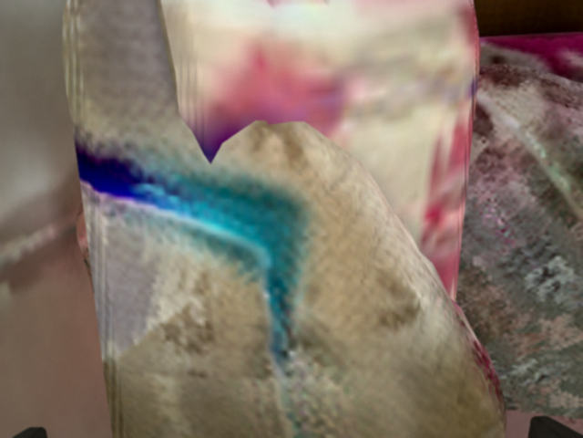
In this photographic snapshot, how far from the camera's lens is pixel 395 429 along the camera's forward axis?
0.099 m

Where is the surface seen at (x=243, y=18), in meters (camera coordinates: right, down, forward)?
(-0.008, -0.032, 0.093)

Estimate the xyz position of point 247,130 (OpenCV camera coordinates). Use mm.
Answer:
(-7, -14, 94)

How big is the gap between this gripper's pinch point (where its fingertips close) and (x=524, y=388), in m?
0.104

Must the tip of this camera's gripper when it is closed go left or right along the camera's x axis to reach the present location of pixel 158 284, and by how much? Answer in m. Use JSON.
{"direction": "left", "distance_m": 0.023}

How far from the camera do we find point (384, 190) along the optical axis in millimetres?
115

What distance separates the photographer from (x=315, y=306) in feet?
0.314

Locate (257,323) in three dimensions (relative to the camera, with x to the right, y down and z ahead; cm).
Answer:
(-0.6, 1.7, 9.7)

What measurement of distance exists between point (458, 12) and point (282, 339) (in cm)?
7.0

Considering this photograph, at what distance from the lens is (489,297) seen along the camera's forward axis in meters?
0.178

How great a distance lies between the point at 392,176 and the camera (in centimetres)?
11.5

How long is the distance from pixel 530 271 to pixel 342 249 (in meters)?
0.099

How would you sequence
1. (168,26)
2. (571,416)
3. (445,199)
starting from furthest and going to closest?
1. (571,416)
2. (445,199)
3. (168,26)

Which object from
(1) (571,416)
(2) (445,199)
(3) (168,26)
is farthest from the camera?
(1) (571,416)

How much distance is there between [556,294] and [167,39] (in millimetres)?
138

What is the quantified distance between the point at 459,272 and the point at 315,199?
0.095 m

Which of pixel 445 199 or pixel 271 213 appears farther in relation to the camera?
pixel 445 199

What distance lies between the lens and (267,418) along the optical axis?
103mm

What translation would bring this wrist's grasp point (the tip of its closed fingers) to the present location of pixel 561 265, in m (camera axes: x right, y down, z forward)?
(0.079, -0.030, 0.059)

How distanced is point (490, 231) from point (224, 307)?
10.2 cm

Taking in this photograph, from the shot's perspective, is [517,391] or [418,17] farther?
[517,391]

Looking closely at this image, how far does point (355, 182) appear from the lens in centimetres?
10.5

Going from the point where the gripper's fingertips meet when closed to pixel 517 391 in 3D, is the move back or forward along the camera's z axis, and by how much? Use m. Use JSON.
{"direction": "forward", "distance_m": 0.074}

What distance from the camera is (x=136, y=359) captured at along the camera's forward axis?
10.7 cm

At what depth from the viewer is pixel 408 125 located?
4.45 inches
